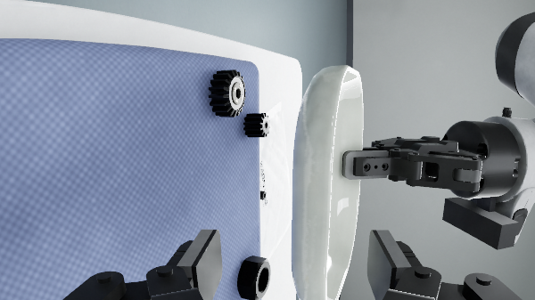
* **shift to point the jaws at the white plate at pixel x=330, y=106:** Right by 15mm / up by 57mm
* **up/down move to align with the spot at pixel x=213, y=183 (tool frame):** Down by 37mm
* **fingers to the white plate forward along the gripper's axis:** 31mm
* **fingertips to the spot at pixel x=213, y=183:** 279mm
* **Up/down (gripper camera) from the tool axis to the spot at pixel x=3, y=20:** Up
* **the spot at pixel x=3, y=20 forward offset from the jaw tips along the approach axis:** 61mm
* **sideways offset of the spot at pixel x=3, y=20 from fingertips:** Left by 190mm
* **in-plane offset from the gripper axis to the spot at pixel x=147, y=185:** Left by 126mm / down by 12mm
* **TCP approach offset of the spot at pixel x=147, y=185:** 158mm
